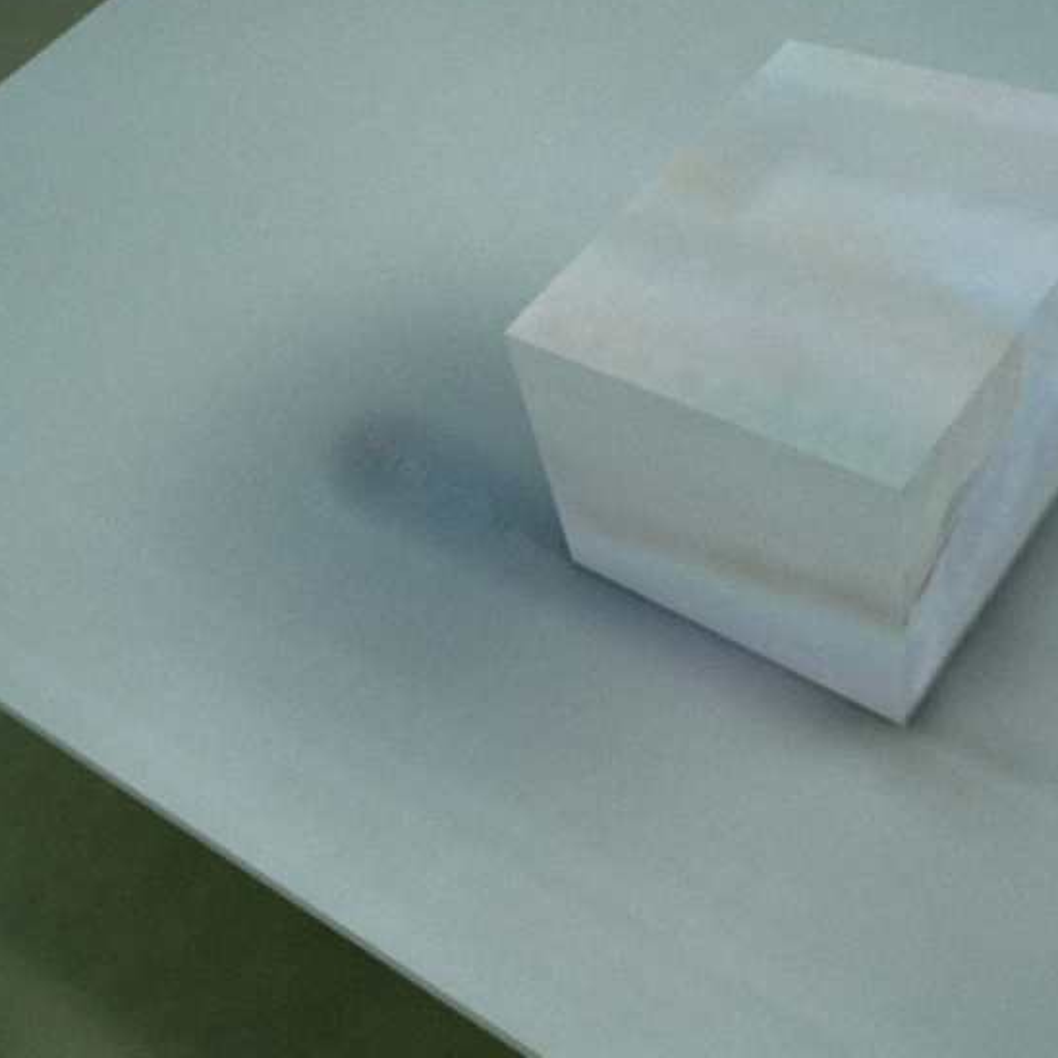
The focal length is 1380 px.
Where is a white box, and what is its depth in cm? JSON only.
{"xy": [728, 365], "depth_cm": 62.7}
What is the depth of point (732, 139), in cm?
73.4
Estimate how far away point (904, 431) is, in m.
0.579
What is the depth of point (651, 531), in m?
0.726
